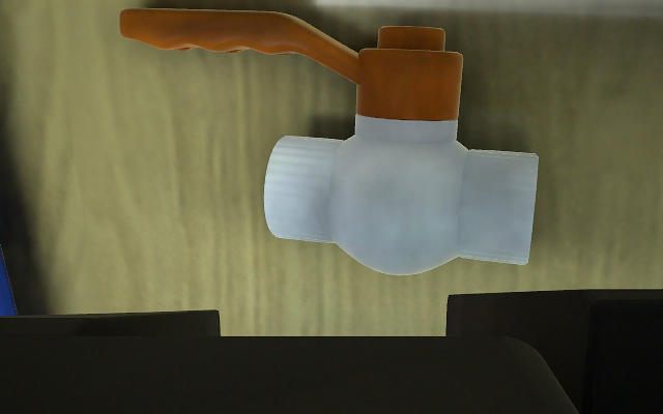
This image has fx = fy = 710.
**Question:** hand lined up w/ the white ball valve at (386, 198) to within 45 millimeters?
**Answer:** Yes.

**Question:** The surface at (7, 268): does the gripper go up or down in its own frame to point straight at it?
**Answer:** Down.

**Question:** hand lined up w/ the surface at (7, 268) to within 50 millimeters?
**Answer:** No.

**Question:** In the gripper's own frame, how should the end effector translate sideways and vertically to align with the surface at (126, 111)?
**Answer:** Left by 66 millimeters / up by 40 millimeters.

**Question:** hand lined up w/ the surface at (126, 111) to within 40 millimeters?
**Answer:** No.

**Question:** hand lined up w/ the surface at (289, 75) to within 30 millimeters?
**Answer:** No.

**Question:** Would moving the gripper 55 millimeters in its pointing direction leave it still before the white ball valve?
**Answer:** No.

